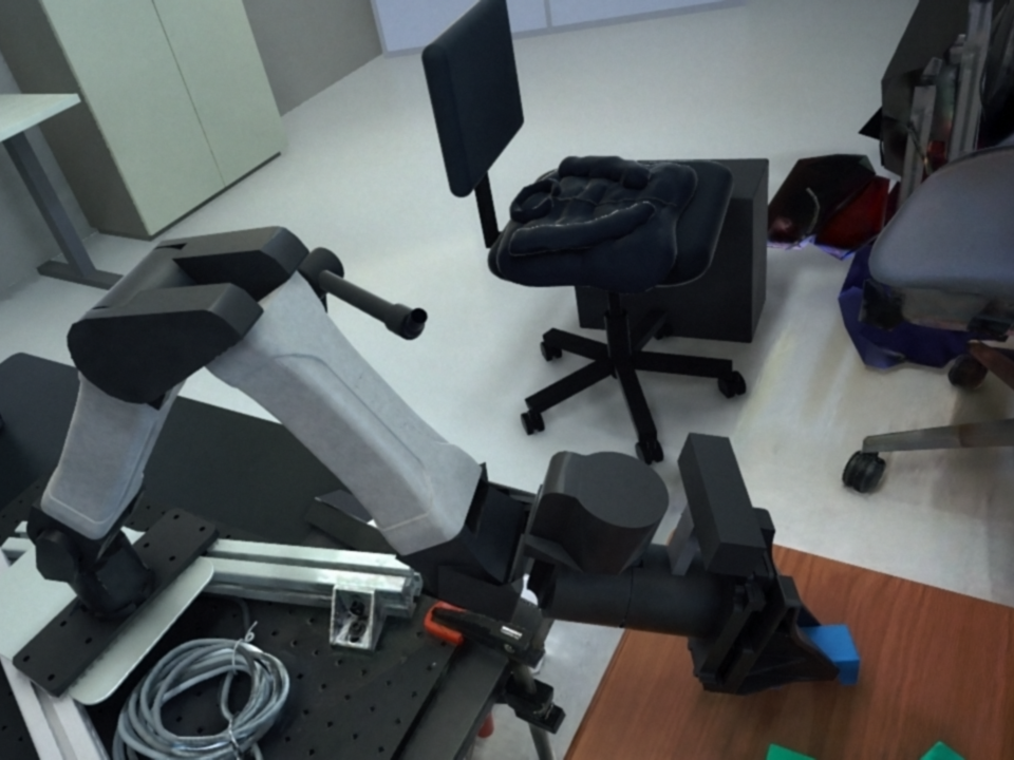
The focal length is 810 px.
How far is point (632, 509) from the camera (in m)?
0.460
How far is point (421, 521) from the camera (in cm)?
49.8
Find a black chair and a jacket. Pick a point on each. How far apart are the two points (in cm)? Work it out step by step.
Black chair: pixel (468, 115), depth ≈ 161.1 cm
Jacket: pixel (555, 214), depth ≈ 168.1 cm
Gap in the image plane ≈ 25.9 cm
Depth gap = 168.1 − 161.1 = 7.0 cm
Total distance = √(gap in the image plane² + depth gap²) = √(25.9² + 7.0²) = 26.8 cm
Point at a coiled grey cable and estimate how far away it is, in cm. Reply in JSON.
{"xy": [265, 695], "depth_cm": 66.7}
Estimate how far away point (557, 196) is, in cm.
172.4
